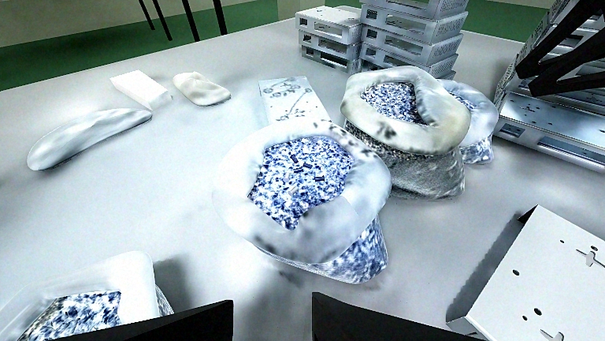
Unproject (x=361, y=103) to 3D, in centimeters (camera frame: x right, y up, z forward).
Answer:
(5.5, 6.1, 20.4)

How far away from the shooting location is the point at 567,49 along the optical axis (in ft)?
0.895

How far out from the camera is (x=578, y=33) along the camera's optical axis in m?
0.261

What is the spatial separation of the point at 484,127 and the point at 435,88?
91 mm

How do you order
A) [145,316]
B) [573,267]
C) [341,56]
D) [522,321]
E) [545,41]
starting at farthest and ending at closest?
[341,56] > [545,41] > [573,267] > [522,321] > [145,316]

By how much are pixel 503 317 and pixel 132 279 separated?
0.225m

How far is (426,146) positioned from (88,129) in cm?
40.9

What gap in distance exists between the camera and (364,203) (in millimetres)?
151

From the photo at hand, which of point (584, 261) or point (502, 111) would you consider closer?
point (584, 261)

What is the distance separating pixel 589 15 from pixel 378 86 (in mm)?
165

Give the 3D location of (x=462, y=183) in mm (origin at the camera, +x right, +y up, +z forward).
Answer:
(161, -13, 223)

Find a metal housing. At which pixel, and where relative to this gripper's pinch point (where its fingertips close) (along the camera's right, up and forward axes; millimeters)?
(589, 134), offset (348, 96, 176)

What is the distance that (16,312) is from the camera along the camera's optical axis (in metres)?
0.116

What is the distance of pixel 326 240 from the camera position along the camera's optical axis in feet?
0.466

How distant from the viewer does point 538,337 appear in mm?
131

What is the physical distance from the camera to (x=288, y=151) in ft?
0.680

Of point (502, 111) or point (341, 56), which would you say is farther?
point (341, 56)

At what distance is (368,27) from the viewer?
381 millimetres

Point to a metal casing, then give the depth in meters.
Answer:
(359, 61), 0.429 meters
